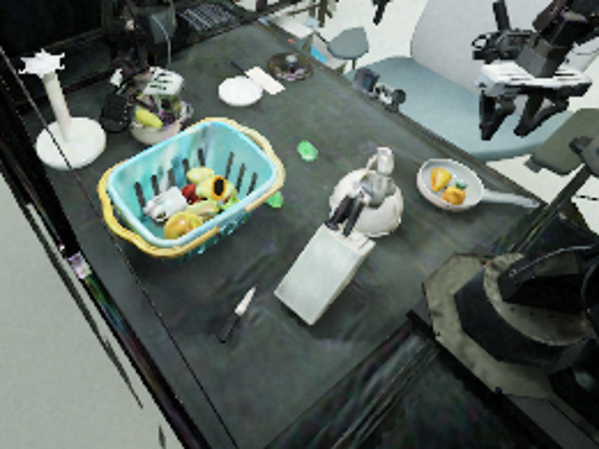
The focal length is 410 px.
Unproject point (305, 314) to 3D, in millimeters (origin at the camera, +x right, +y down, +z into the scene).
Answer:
(-7, 126, 621)

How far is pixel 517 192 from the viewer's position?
0.892 metres

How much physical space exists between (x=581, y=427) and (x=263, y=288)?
1.376 ft

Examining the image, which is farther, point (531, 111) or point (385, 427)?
point (531, 111)

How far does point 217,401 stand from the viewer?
558mm

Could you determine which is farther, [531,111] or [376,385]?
[531,111]

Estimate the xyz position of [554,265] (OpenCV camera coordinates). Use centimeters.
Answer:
(26.2, 3.9, 51.8)

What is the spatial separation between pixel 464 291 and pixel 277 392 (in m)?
0.296

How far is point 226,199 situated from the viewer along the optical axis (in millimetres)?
692

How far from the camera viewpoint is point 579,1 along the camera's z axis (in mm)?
502

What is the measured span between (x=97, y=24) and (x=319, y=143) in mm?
748

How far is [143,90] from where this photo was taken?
0.685 meters

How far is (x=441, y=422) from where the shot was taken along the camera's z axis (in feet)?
2.020

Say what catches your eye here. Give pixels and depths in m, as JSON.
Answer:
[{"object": "slanted block", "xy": [309, 291], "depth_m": 0.610}, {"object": "frying pan", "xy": [459, 169], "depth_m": 0.866}, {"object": "teal basket", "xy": [148, 164], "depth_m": 0.616}]

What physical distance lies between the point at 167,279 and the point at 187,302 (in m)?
0.052

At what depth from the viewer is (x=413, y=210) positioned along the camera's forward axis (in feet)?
2.672

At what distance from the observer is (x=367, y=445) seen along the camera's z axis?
0.577 metres
